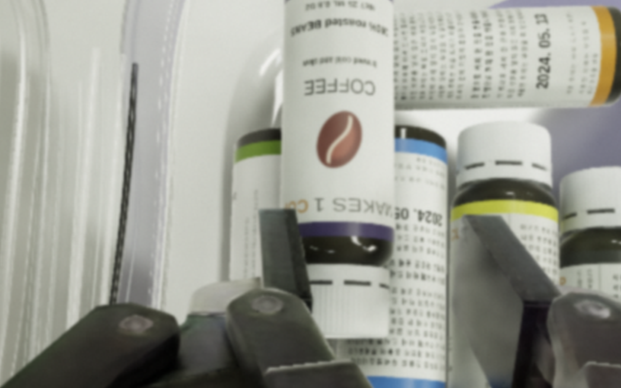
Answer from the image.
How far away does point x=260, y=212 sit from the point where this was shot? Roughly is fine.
6 inches.
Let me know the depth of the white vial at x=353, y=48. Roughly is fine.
7 inches.
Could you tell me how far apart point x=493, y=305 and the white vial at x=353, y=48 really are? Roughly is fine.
2 inches.
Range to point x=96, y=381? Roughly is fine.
4 inches.
